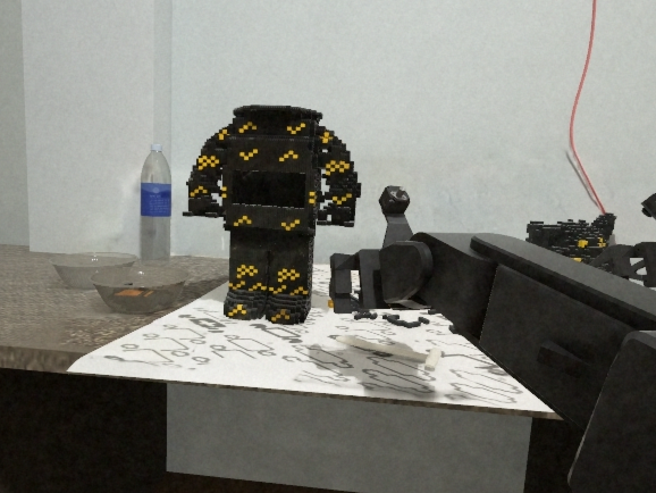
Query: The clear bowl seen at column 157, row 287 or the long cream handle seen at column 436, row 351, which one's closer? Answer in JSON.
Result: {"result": "long cream handle"}
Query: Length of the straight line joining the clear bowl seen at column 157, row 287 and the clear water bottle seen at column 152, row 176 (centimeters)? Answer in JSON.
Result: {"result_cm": 48.1}
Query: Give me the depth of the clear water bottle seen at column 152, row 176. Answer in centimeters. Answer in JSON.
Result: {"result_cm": 100.4}
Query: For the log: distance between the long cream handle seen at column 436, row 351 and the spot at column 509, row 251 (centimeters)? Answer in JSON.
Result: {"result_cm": 29.3}
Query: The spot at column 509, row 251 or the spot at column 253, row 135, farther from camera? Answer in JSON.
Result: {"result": "spot at column 253, row 135"}
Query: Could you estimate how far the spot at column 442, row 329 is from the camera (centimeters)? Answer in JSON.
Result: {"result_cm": 66.3}
